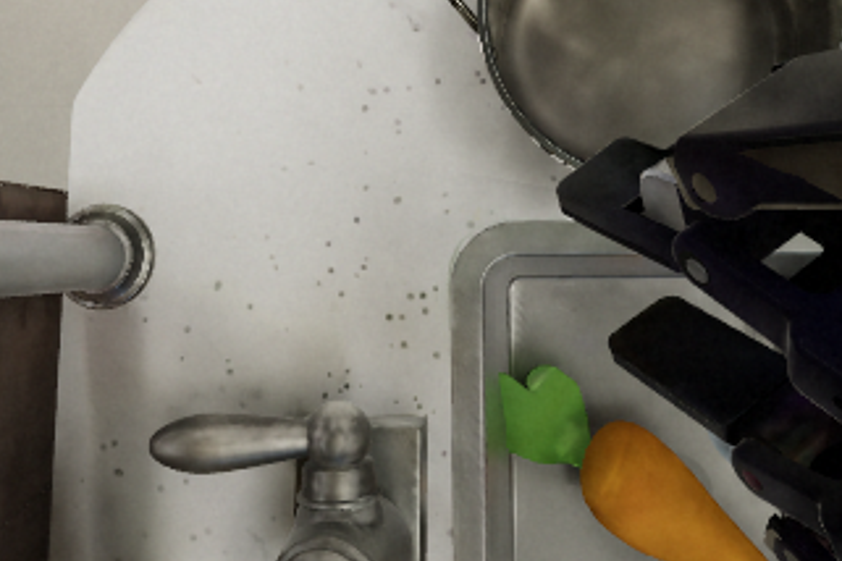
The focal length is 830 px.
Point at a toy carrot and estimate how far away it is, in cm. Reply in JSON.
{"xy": [699, 536], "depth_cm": 35.4}
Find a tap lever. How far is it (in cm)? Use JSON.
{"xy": [213, 444], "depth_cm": 29.0}
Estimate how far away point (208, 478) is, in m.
0.349
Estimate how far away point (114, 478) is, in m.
0.353
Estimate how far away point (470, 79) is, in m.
0.357
